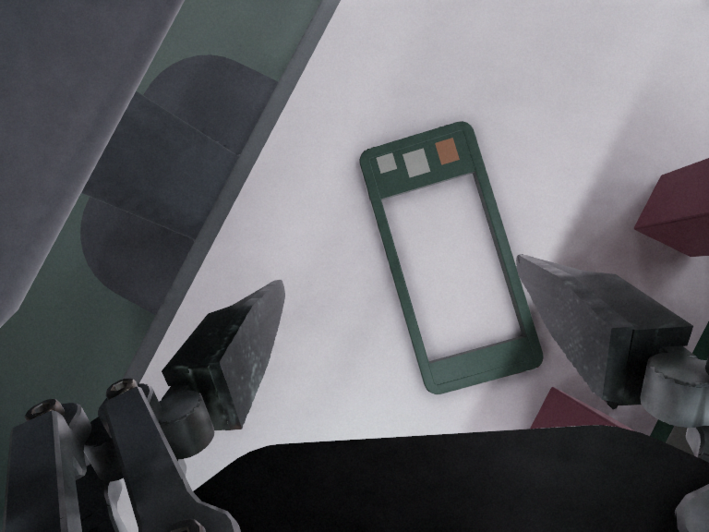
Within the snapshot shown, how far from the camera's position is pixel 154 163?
535 millimetres

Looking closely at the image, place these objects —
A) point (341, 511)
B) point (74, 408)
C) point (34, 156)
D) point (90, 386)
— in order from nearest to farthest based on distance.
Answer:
point (341, 511)
point (74, 408)
point (34, 156)
point (90, 386)

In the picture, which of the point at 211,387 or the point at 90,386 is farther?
the point at 90,386

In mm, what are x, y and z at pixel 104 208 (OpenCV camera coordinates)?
(-521, -120, 752)

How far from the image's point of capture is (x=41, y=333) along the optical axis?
103.8 cm

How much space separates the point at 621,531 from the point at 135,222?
2.820 ft

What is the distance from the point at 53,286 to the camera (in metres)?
1.041

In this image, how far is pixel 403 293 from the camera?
0.231m

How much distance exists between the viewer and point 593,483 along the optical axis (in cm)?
4.4

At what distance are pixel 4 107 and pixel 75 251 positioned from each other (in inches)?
46.76

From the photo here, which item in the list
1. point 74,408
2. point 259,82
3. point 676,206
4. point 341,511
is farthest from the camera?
point 259,82

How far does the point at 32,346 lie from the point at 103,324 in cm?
22.1

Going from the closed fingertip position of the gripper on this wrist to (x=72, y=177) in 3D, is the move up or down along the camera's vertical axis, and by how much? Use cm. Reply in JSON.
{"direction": "up", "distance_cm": 3.1}

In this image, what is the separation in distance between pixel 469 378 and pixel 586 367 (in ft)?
0.491

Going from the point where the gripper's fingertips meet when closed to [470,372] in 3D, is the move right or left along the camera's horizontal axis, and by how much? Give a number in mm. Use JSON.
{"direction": "right", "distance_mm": 57}

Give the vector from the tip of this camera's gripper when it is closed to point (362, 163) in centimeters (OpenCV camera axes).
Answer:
(-1.1, -6.8, 9.3)

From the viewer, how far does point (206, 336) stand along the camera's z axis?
93mm

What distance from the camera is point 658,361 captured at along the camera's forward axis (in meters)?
0.070

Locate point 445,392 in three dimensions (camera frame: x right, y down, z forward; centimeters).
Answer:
(5.8, 8.0, 22.8)

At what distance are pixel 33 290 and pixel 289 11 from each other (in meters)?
1.090

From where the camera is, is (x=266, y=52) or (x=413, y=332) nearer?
(x=413, y=332)

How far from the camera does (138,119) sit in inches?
19.96

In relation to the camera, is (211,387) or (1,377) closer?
(211,387)

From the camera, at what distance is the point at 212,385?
3.27 inches

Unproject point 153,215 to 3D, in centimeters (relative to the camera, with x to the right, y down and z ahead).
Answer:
(-31.5, -7.9, 56.6)

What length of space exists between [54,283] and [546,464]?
4.376ft

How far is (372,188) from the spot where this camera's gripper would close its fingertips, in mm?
105
